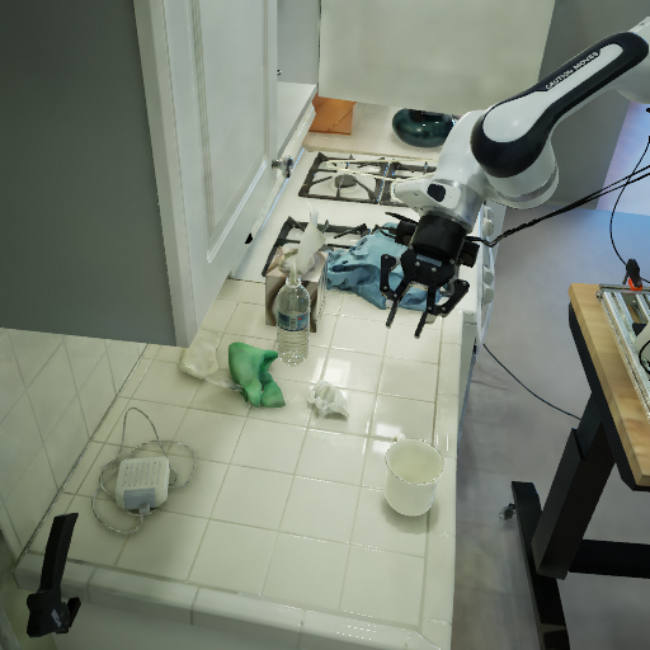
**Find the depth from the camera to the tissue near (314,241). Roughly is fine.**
Roughly 1.3 m

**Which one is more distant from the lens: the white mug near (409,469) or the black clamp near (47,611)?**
The white mug

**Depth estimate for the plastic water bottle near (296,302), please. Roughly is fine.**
Roughly 1.2 m

